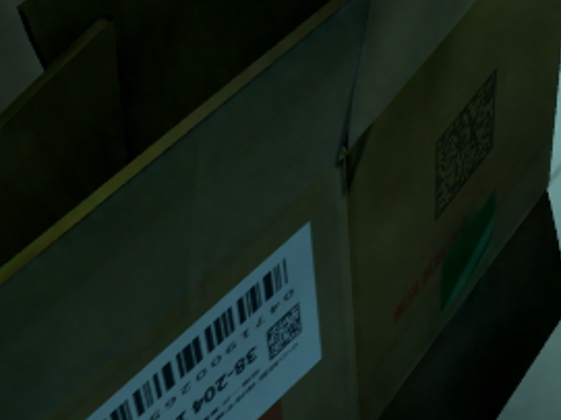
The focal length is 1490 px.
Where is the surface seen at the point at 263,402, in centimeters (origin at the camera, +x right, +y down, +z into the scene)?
(-0.5, 6.1, 47.5)

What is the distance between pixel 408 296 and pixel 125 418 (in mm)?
151

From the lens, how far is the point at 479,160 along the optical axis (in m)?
0.539

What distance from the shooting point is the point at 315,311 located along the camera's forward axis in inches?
18.54

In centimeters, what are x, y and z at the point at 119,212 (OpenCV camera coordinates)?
(-3.7, 0.0, 33.6)

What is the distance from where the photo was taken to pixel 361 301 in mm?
494

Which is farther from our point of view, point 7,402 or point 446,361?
point 446,361

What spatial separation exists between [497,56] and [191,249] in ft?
0.560

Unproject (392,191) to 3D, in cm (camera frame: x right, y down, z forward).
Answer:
(3.6, -0.6, 47.9)

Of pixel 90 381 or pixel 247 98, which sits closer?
pixel 247 98

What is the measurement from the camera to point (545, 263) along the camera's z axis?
0.644 meters

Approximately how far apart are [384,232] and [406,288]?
0.046 metres

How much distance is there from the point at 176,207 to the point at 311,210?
0.272ft

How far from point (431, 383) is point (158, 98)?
21.9 cm

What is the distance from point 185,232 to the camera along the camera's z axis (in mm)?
376

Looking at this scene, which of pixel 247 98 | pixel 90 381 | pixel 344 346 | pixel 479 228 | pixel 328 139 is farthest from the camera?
pixel 479 228

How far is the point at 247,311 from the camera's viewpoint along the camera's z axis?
1.434 feet

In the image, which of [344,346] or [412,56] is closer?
[412,56]

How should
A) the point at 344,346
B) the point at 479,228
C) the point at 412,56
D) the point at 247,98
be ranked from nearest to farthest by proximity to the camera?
the point at 247,98 < the point at 412,56 < the point at 344,346 < the point at 479,228

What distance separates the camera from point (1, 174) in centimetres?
35.1

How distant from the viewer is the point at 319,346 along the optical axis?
486 mm

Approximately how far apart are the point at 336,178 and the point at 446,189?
92 mm

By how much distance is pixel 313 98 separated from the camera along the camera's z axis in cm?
38.6
